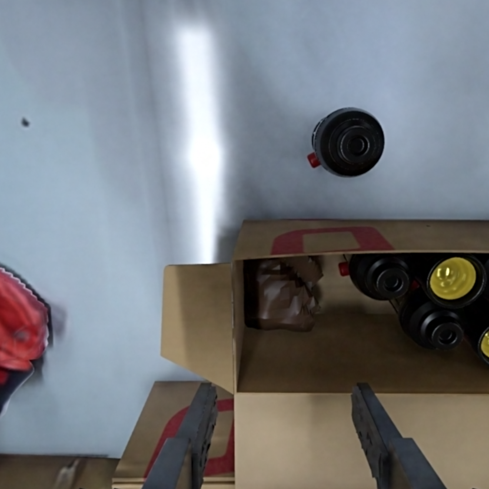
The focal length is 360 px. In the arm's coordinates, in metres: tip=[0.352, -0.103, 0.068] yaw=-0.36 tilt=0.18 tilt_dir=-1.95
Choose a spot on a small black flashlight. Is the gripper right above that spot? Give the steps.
Small black flashlight: pixel (346, 150)
Going straight down, the gripper lands at: (278, 291)
Gap right in the picture ≈ 0.034 m
Gap up in the picture ≈ 0.097 m
Picture right, in the arm's axes = (cos(yaw), sin(yaw)) = (cos(-0.36), sin(-0.36)) = (0.936, -0.352)
Picture up, in the arm's axes = (-sin(yaw), cos(yaw)) = (0.352, 0.936)
Move = gap right × picture right + gap up × picture up = 0.034 × (0.936, -0.352) + 0.097 × (0.352, 0.936) = (0.066, 0.079) m
Target = tip + move = (0.352, -0.103) + (0.066, 0.079) = (0.418, -0.024) m
Distance to move = √(0.066² + 0.079²) = 0.103 m
Lined up (within 0.02 m)? 0.103 ≥ 0.02, so no
